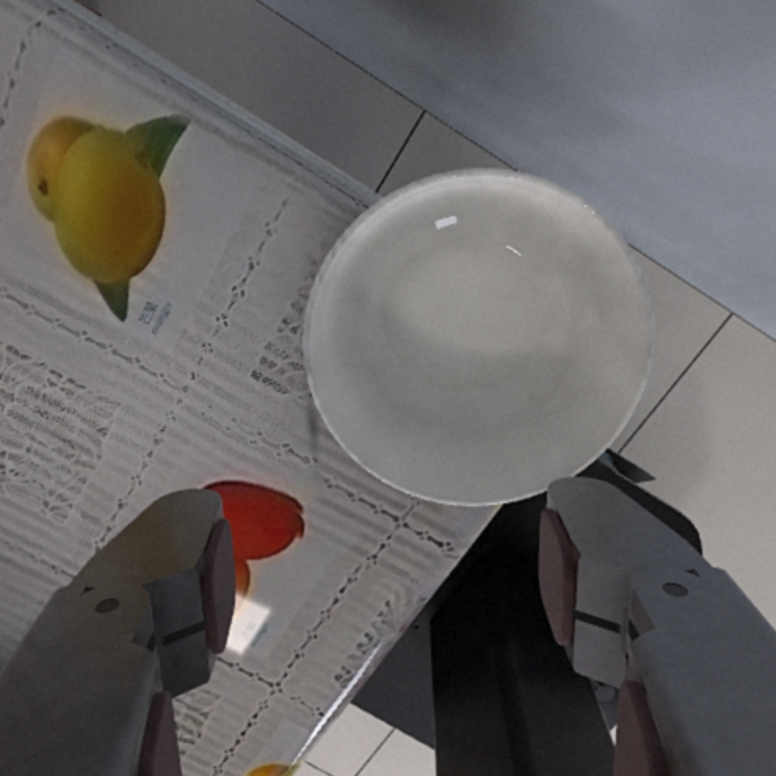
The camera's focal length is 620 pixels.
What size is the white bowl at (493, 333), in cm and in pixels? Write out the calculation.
True span ≈ 12.8 cm
Opposite edges: (355, 460), (601, 214)
Span in pixels = √((601 − 355)² + (460 − 214)²) = 348 px
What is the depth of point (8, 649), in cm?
35.6
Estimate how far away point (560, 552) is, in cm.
15.8
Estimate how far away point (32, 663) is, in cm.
11.8
